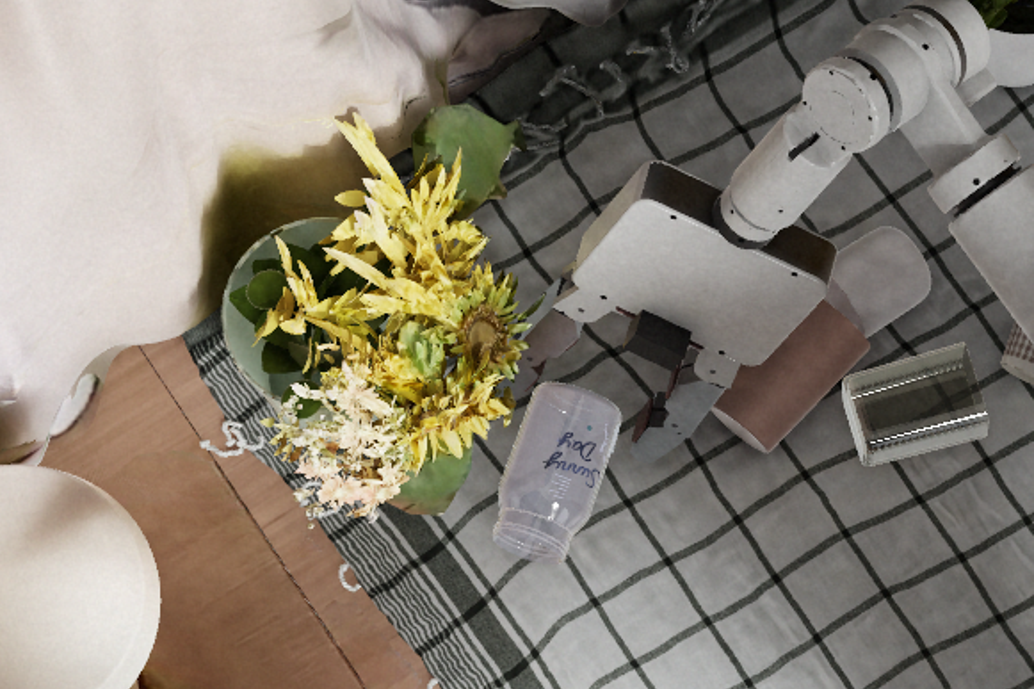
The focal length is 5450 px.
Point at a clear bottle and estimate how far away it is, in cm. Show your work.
Location: (557, 440)
Endpoints: (523, 558), (585, 388)
Span in pixels = sqrt((585 - 523)^2 + (558 - 388)^2) = 181 px
Actual span: about 13.7 cm
Distance = focal length * actual span / span in pixels = 5450 * 13.7 / 181 = 412.5 cm
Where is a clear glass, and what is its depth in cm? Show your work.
Location: (899, 424)
Endpoints: (850, 425), (978, 388)
Span in pixels = sqrt((978 - 850)^2 + (425 - 388)^2) = 133 px
Actual span: about 10.0 cm
Distance = focal length * actual span / span in pixels = 5450 * 10.0 / 133 = 409.8 cm
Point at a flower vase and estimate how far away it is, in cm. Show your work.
Location: (301, 307)
Endpoints: (363, 119), (406, 512)
Span in pixels = sqrt((406 - 363)^2 + (512 - 119)^2) = 395 px
Actual span: about 29.6 cm
Distance = focal length * actual span / span in pixels = 5450 * 29.6 / 395 = 408.4 cm
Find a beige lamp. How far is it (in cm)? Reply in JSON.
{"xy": [40, 622], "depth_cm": 377.8}
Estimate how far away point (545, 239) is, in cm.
414.0
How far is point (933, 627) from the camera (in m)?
4.04
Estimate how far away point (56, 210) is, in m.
3.70
